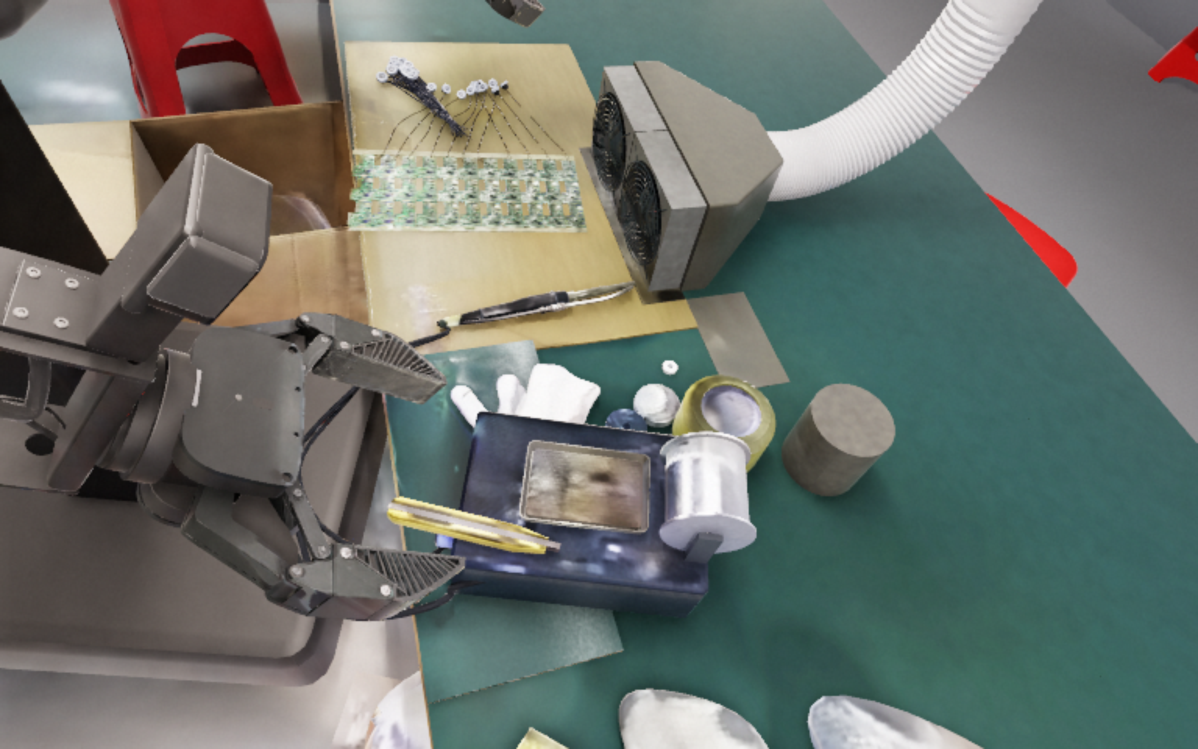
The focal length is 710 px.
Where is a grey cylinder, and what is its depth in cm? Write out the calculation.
Position in the image: (836, 445)
Edges: (795, 480), (876, 396)
Span in pixels = sqrt((876 - 795)^2 + (480 - 396)^2) = 117 px
Physical span: about 10.9 cm
Distance = focal length * physical span / span in pixels = 710 * 10.9 / 117 = 66.1 cm
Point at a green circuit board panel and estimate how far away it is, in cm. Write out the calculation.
Position in the image: (526, 175)
Edges: (357, 187), (580, 190)
Span in pixels = sqrt((580 - 357)^2 + (190 - 187)^2) = 223 px
Physical span: about 26.6 cm
Distance = focal length * physical span / span in pixels = 710 * 26.6 / 223 = 84.7 cm
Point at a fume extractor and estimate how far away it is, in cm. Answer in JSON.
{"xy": [680, 202], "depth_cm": 71.0}
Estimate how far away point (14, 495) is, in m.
1.048
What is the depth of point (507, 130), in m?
0.936
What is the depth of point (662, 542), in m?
0.550
